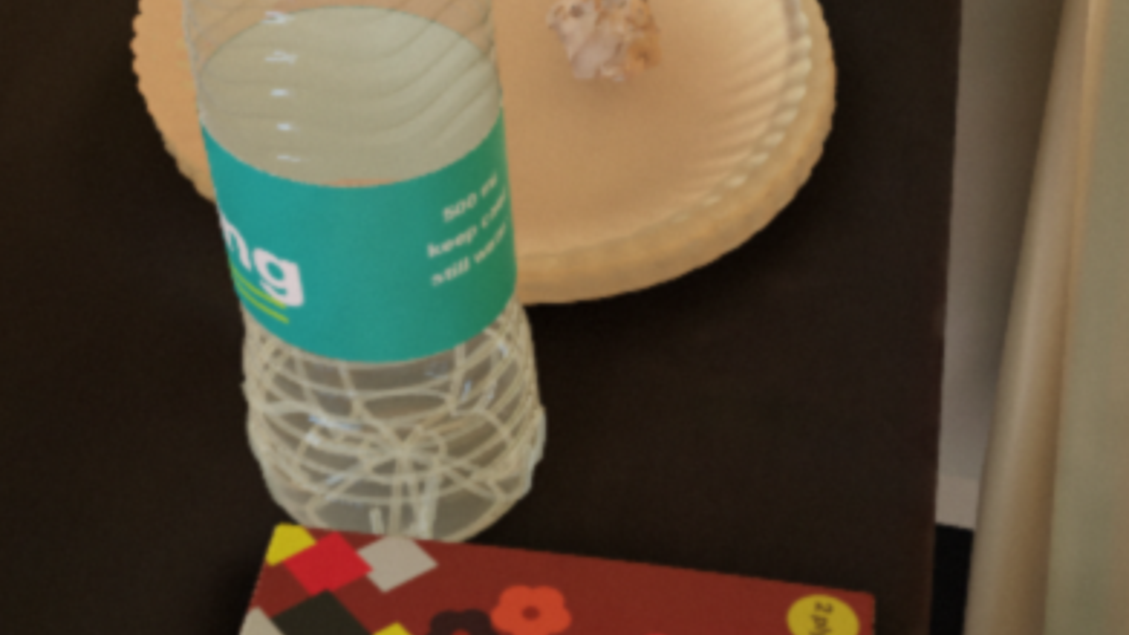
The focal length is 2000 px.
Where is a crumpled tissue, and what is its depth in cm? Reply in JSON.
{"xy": [593, 24], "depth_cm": 55.0}
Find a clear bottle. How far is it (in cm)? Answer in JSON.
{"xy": [330, 287], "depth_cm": 41.0}
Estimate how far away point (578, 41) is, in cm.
55.2
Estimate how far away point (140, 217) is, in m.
0.570
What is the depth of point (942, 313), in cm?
51.3
